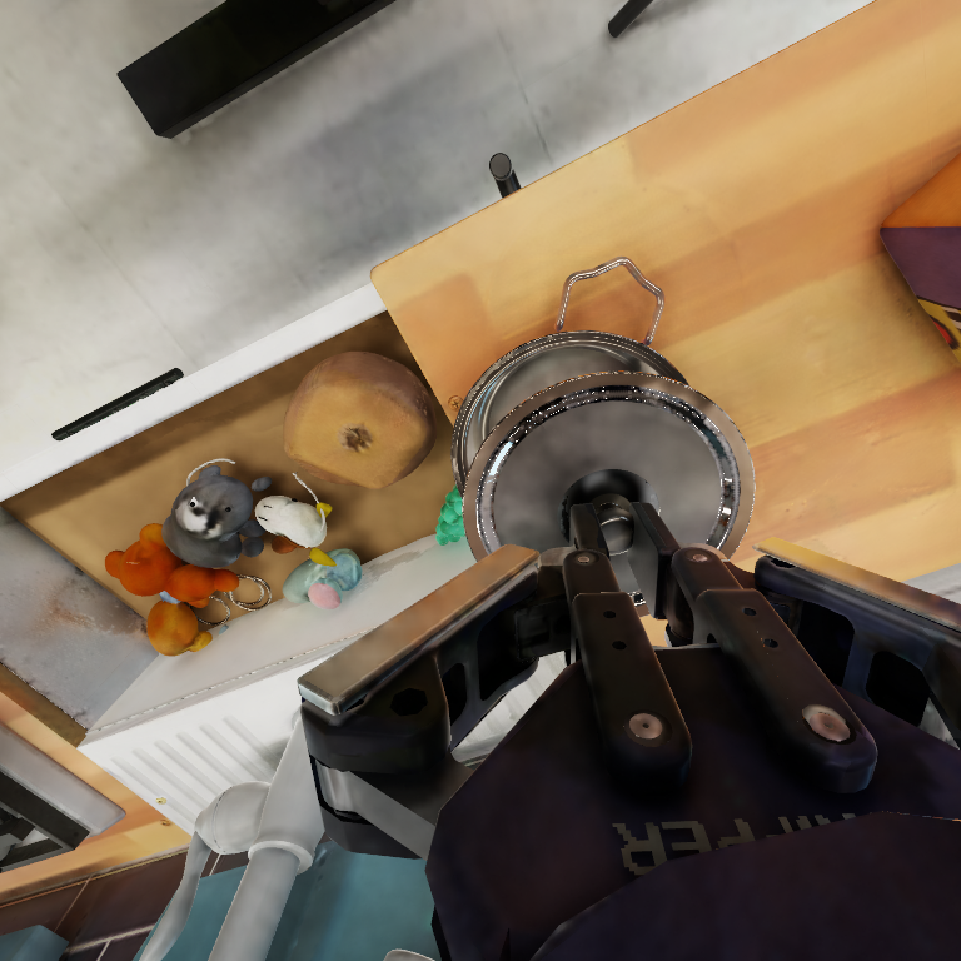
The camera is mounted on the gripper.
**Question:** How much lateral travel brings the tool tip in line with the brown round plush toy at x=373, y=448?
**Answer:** left 109 mm

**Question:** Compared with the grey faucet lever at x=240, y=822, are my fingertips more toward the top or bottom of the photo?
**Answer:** top

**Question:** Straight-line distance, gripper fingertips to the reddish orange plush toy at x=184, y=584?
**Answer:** 302 mm

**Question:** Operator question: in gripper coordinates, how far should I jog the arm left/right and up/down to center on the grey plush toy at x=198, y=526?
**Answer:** left 219 mm; down 52 mm

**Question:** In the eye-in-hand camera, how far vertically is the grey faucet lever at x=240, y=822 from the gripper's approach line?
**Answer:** down 184 mm

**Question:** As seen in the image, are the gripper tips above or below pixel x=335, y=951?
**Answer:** above

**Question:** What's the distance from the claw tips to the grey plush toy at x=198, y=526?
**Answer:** 256 mm

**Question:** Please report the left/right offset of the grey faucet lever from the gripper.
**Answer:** left 177 mm

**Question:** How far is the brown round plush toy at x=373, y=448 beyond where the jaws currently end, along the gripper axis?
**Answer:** 107 mm

